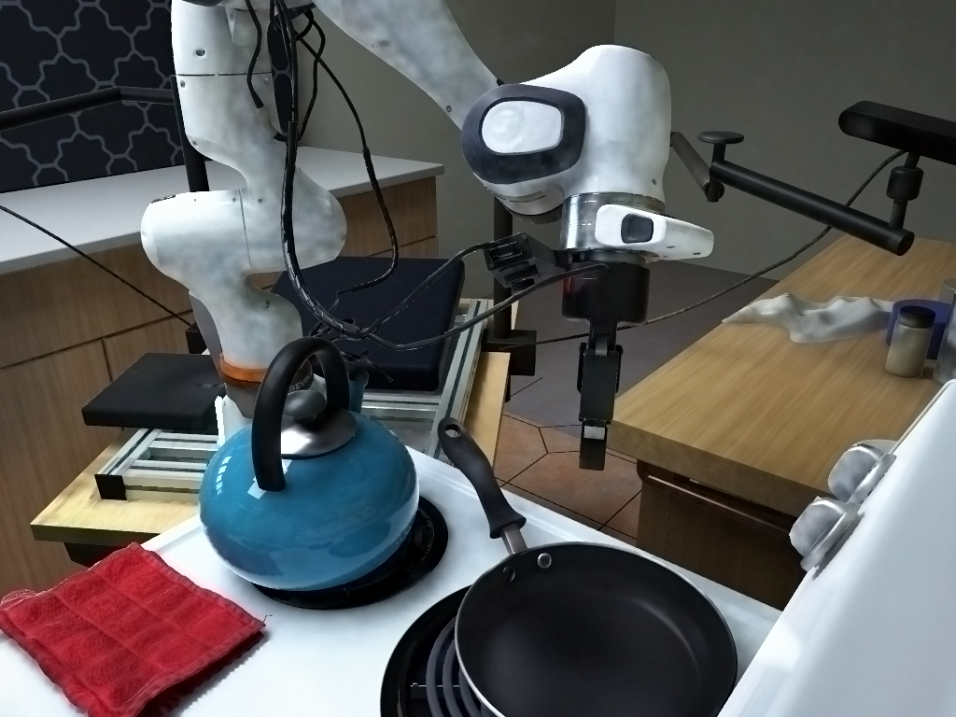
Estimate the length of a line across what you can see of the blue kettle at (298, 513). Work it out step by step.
True size ≈ 17.5 cm
Edge pixels: (256, 583), (360, 413)
Apparent size = √((360 - 256)² + (583 - 413)²) = 199 px
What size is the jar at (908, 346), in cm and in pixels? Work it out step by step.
True size ≈ 9.9 cm
Edge pixels: (901, 377), (919, 306)
Apparent size = √((919 - 901)² + (377 - 306)²) = 73 px
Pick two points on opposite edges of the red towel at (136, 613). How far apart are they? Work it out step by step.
True size ≈ 12.9 cm
Edge pixels: (60, 687), (180, 573)
Apparent size = √((180 - 60)² + (687 - 573)²) = 166 px
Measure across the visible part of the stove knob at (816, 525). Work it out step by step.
True size ≈ 2.6 cm
Edge pixels: (802, 514), (838, 542)
Apparent size = √((838 - 802)² + (542 - 514)²) = 46 px
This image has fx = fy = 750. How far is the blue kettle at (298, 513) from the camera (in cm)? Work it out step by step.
Depth = focal length × true size / apparent size = 750 × 17.5 / 199 = 66.0 cm
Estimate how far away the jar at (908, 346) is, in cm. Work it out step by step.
Depth = focal length × true size / apparent size = 750 × 9.9 / 73 = 101.7 cm
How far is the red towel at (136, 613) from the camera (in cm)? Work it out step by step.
Depth = focal length × true size / apparent size = 750 × 12.9 / 166 = 58.3 cm
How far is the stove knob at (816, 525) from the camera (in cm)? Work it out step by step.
Depth = focal length × true size / apparent size = 750 × 2.6 / 46 = 42.4 cm
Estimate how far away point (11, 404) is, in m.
1.58
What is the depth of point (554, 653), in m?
0.58
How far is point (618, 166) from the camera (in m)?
0.62
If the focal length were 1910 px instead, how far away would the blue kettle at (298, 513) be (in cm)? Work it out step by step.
Depth = focal length × true size / apparent size = 1910 × 17.5 / 199 = 168.0 cm
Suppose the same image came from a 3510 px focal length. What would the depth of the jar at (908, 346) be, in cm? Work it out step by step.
Depth = focal length × true size / apparent size = 3510 × 9.9 / 73 = 476.0 cm
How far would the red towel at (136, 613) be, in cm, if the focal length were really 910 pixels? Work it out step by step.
Depth = focal length × true size / apparent size = 910 × 12.9 / 166 = 70.7 cm
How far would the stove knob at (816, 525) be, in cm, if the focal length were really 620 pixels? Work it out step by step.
Depth = focal length × true size / apparent size = 620 × 2.6 / 46 = 35.0 cm
